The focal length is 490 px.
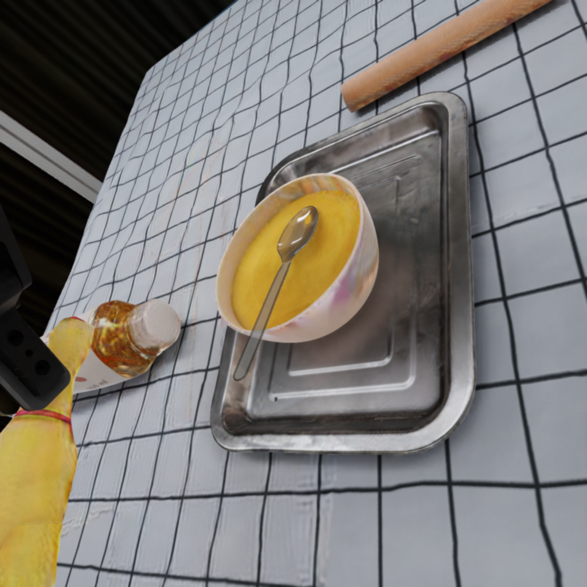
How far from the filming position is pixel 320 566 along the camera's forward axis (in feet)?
0.835

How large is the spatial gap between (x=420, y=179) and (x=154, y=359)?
266mm

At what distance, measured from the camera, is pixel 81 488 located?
1.362 ft

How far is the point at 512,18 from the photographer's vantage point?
1.152 feet

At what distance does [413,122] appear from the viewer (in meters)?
0.360

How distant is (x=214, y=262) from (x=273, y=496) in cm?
23.1

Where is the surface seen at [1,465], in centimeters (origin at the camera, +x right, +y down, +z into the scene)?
(-11.2, 6.6, 18.7)

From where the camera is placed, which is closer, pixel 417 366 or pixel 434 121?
pixel 417 366

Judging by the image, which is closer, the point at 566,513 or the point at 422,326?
the point at 566,513

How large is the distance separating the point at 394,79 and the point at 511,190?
0.525ft

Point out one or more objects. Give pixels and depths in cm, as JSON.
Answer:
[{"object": "clear spoon", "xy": [294, 232], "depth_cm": 33.1}, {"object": "brown wooden rolling pin", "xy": [398, 62], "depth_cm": 39.0}]

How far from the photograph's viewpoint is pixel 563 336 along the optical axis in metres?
0.235

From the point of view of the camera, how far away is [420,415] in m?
0.258

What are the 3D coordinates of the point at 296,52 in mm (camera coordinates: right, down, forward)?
(3, -278, 561)

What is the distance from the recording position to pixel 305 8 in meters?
0.607

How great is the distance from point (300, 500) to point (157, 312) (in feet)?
0.656

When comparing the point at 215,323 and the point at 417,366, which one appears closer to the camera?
the point at 417,366

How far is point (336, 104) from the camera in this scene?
1.511ft
